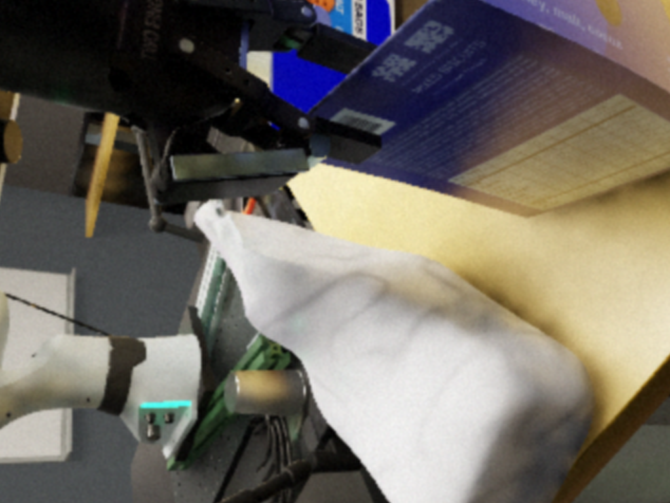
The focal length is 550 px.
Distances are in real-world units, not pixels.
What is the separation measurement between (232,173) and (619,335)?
0.29m

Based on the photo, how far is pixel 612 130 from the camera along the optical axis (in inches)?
12.06

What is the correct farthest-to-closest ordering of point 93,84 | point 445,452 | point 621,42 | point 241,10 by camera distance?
point 445,452 > point 621,42 > point 241,10 > point 93,84

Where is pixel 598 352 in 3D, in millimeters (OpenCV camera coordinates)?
(179, 68, 378)

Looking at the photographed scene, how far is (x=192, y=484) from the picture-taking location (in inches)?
39.26

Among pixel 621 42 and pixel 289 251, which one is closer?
pixel 621 42

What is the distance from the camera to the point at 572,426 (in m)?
0.35

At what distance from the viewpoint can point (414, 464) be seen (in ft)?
1.12

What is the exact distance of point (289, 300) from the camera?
0.37 metres

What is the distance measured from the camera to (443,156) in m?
0.34

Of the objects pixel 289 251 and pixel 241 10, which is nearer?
pixel 241 10

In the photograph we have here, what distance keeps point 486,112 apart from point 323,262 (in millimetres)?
154

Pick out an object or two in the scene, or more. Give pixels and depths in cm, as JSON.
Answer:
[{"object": "metal cup", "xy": [262, 393], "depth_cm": 68.4}, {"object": "white sack", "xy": [484, 431], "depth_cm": 31.8}]

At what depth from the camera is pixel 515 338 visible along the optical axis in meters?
0.36

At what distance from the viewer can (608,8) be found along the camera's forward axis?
25.6cm

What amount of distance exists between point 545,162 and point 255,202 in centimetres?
63.9

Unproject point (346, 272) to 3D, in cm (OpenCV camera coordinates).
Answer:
(0.7, 1.5, 38.3)

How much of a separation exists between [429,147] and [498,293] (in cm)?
18.5
